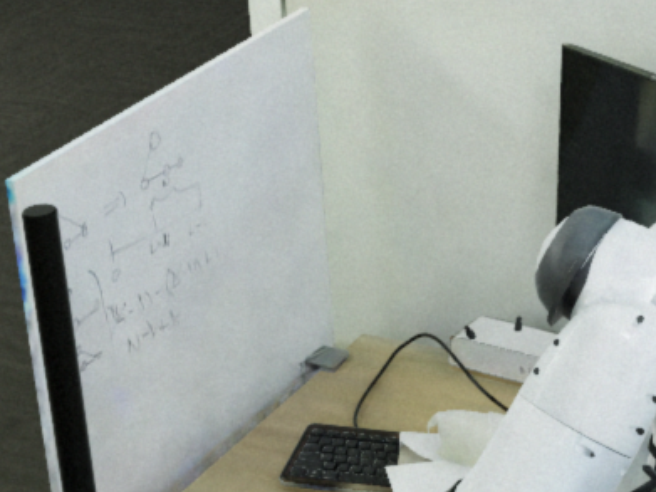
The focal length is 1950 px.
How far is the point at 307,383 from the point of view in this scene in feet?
9.647

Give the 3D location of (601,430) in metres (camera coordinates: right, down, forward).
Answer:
(0.222, 0.150, 1.602)

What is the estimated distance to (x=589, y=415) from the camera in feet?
5.250

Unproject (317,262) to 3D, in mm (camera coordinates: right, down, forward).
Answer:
(-16, 26, 3009)

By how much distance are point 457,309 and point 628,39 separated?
1.799 feet

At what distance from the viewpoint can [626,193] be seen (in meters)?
2.635

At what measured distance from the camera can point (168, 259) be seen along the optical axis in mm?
2637

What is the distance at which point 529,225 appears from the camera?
9.645 ft

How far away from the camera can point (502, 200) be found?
2946 mm

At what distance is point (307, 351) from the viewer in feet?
9.913

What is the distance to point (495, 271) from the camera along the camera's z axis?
9.848 feet

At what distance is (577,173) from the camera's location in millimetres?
2721

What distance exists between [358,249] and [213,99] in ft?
1.723

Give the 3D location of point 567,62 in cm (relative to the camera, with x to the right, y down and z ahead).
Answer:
(32.6, -24.9, 268.8)
